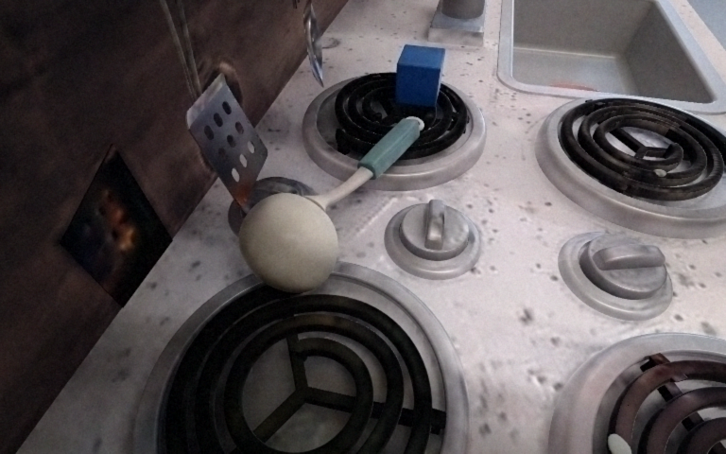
The width of the blue cube is three centimetres.
When the teal handled utensil @ x=278, y=251 and the blue cube are compared by distance to the camera, the closer is the teal handled utensil.
Seen from the camera, of the slotted spatula and the silver utensil @ x=307, y=11 the further one is the silver utensil.
Measured in 3D, the distance from the stove knob @ x=633, y=267 to the blue cube @ x=427, y=69 is seventeen centimetres.
